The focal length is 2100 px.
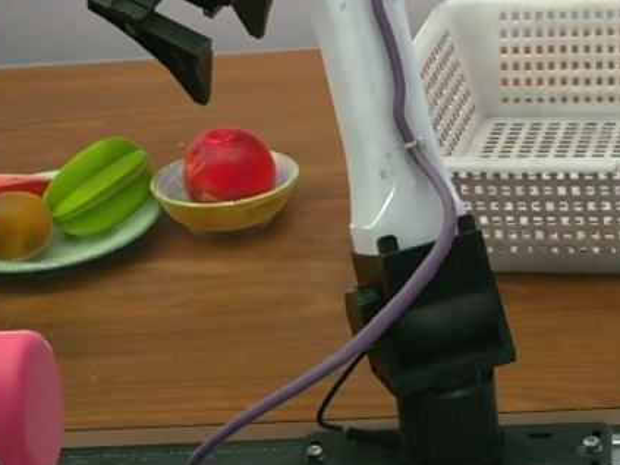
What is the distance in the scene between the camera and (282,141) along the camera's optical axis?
6.101 ft

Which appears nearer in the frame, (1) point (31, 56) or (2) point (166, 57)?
(2) point (166, 57)

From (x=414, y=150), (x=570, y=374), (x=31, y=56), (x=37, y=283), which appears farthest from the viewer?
(x=31, y=56)

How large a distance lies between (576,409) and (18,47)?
3.004 feet

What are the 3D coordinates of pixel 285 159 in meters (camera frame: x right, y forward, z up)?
(-0.020, 1.732, 0.060)

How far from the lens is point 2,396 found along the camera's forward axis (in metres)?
0.623

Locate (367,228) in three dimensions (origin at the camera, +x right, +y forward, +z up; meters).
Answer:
(0.034, 1.265, 0.003)

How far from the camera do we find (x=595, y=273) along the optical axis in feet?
5.122

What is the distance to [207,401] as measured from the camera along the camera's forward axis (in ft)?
4.790

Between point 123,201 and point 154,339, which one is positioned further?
point 123,201

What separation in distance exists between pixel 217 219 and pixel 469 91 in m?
0.279

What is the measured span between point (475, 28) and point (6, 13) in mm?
531

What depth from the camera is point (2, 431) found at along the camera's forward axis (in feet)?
2.042

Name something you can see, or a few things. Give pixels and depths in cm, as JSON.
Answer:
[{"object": "green star fruit", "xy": [94, 189], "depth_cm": 168.5}]

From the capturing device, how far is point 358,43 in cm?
125.2

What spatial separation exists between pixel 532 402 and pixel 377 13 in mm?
310

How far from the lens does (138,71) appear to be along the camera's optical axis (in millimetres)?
2060

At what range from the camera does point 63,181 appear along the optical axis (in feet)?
5.547
